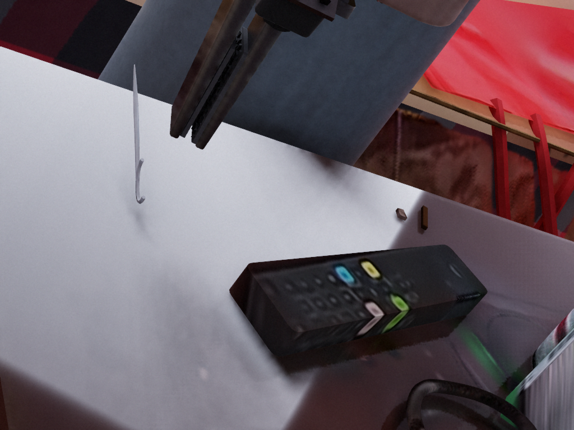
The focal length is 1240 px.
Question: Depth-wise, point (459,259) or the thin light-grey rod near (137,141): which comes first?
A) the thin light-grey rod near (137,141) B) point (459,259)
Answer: A

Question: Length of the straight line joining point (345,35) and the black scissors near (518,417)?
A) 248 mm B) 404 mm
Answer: A

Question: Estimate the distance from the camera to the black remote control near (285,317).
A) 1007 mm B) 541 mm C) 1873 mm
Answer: B

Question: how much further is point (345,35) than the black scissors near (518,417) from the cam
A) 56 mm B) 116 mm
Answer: B

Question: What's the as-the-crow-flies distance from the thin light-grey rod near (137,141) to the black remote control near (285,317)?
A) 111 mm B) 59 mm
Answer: A

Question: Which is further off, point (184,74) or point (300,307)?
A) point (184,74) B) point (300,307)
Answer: A

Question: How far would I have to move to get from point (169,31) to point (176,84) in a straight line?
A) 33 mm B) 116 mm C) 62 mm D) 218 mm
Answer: A

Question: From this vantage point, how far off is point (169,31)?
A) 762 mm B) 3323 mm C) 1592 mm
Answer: A

